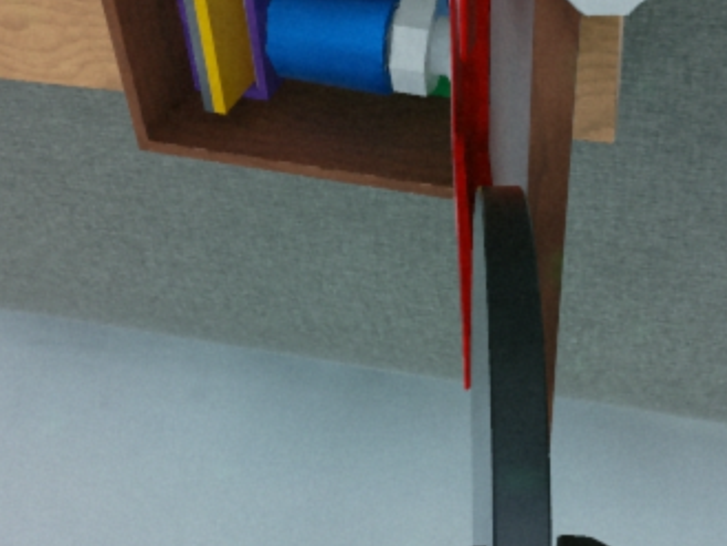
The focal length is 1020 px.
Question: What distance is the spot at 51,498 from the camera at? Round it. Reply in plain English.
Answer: The depth of the spot at 51,498 is 78 cm.

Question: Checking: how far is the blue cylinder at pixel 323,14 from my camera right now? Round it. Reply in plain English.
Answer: The estimated depth of the blue cylinder at pixel 323,14 from the camera is 28 cm.

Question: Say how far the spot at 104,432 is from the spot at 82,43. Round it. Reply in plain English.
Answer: From the spot at 104,432 to the spot at 82,43 it is 49 cm.

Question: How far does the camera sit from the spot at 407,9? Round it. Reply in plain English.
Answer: The range from the camera to the spot at 407,9 is 28 cm.

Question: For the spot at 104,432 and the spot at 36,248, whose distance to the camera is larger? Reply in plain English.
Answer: In terms of distance to the camera, between the spot at 104,432 and the spot at 36,248 the larger belongs to the spot at 104,432.

